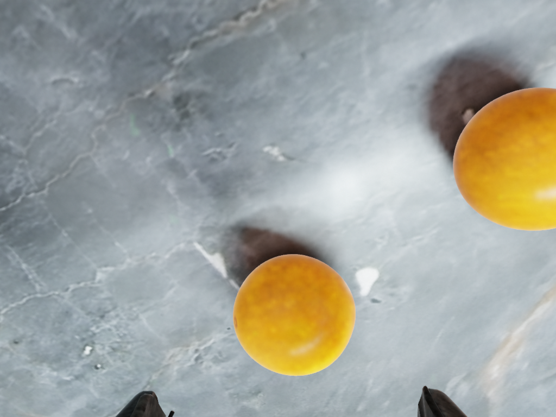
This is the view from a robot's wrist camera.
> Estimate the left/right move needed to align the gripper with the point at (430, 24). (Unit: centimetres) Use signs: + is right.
+3.2
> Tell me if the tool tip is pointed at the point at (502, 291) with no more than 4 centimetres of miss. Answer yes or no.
no
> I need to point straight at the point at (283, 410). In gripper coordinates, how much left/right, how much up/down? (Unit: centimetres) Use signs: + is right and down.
(-0.1, +6.5)
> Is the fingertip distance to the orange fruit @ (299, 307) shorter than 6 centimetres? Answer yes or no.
yes
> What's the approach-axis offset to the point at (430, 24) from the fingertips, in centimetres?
5.2
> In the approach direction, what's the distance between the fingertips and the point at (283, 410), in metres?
0.052
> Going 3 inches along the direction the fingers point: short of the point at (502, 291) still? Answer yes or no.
no
